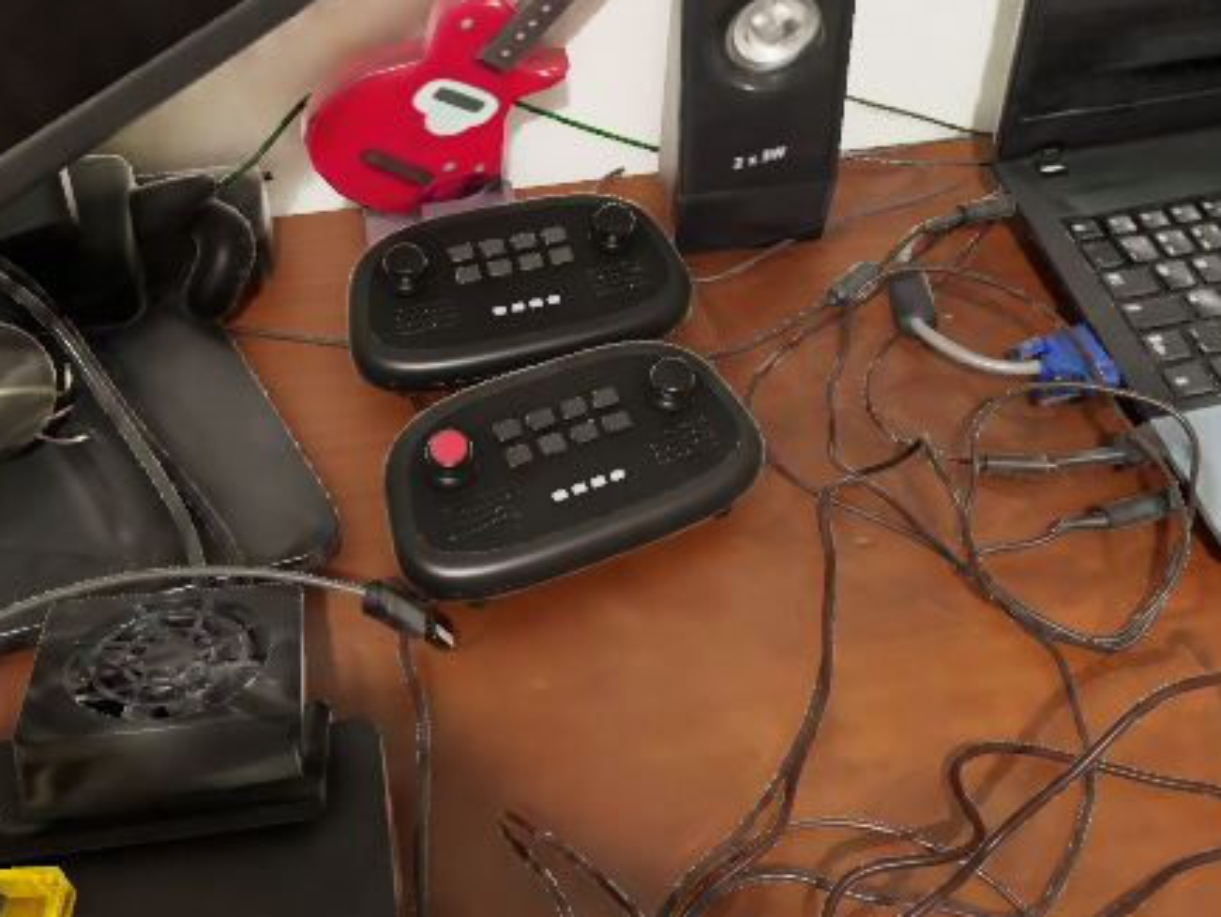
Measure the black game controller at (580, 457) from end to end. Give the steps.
True size ≈ 14.9 cm
Opposite edges: (388, 529), (739, 399)
Size in pixels = √((739 − 388)² + (529 − 399)²) = 374 px
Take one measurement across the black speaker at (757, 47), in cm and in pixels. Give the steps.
True size ≈ 8.7 cm
Opposite edges: (666, 40), (849, 55)
Size in pixels = √((849 − 666)² + (55 − 40)²) = 184 px
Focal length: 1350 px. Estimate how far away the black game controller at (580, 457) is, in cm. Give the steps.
Depth = focal length × true size / size in pixels = 1350 × 14.9 / 374 = 53.8 cm
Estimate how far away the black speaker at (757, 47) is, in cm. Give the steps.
Depth = focal length × true size / size in pixels = 1350 × 8.7 / 184 = 63.8 cm
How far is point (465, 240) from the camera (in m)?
0.60
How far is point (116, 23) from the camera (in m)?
0.41
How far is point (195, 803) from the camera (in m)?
0.41
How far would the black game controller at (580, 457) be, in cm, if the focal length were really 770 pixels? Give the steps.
Depth = focal length × true size / size in pixels = 770 × 14.9 / 374 = 30.7 cm
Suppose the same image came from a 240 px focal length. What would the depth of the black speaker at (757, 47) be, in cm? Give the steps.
Depth = focal length × true size / size in pixels = 240 × 8.7 / 184 = 11.3 cm
